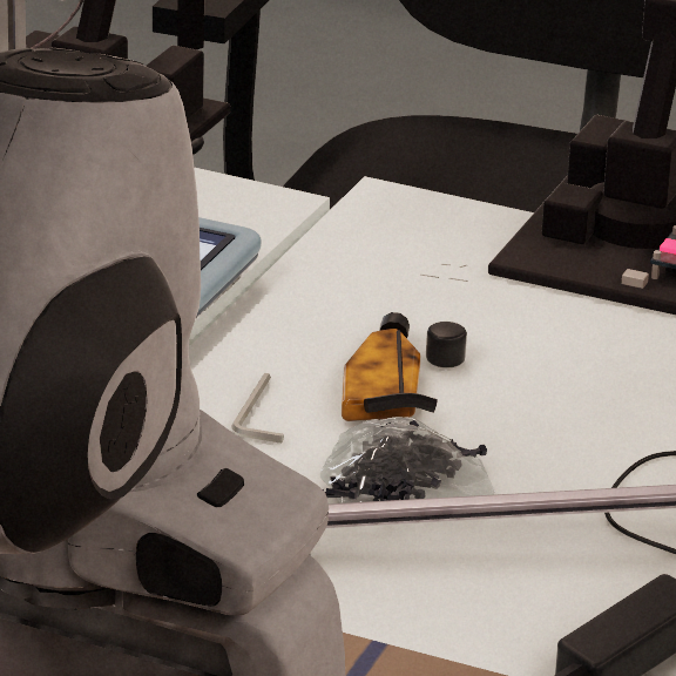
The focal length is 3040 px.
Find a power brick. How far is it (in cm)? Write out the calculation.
Position in the image: (631, 623)
Edges: (620, 599), (661, 662)
Apparent span = sqrt((661 - 620)**2 + (662 - 599)**2) = 75 px
True span ~ 4.4 cm
Distance = focal length * true span / apparent span = 3040 * 4.4 / 75 = 178.3 cm
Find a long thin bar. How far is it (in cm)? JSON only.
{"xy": [603, 502], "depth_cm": 189.4}
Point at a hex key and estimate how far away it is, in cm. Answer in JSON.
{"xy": [264, 380], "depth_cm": 207.0}
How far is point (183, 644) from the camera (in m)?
1.06
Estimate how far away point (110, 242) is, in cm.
96.3
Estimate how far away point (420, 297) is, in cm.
220.6
